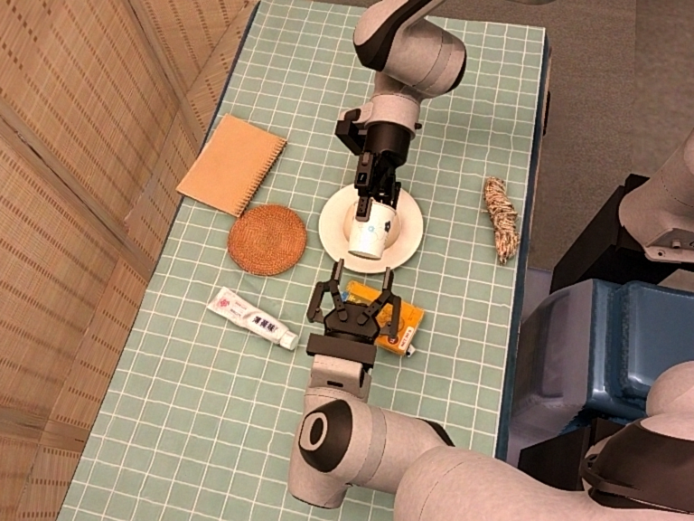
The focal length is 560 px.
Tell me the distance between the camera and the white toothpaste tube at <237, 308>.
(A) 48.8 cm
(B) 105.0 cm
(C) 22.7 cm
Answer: B
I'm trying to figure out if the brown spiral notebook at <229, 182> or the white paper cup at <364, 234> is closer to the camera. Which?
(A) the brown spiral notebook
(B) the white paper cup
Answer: B
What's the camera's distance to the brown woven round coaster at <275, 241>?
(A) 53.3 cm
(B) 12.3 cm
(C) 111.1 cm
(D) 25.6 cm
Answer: C
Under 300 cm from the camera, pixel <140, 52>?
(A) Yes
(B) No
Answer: A
